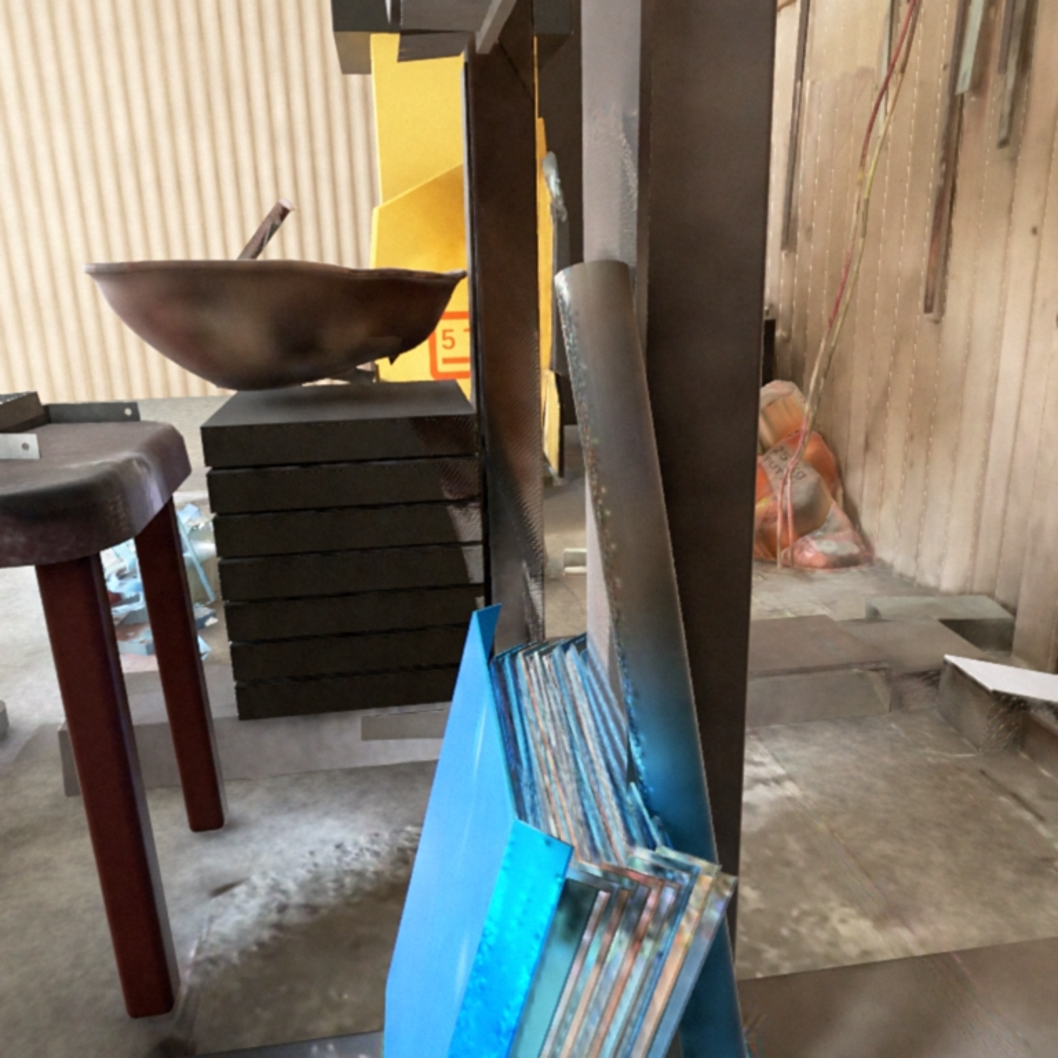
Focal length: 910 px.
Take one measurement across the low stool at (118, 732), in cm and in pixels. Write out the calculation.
True size ≈ 44.6 cm
Edges: (86, 422), (149, 1016)
Apparent size = √((149 - 86)² + (1016 - 422)²) = 597 px
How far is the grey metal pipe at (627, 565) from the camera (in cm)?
37.2
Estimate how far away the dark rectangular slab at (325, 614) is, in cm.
93.5
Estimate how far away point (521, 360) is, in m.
0.95
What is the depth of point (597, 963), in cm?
35.7
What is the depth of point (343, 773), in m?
0.99
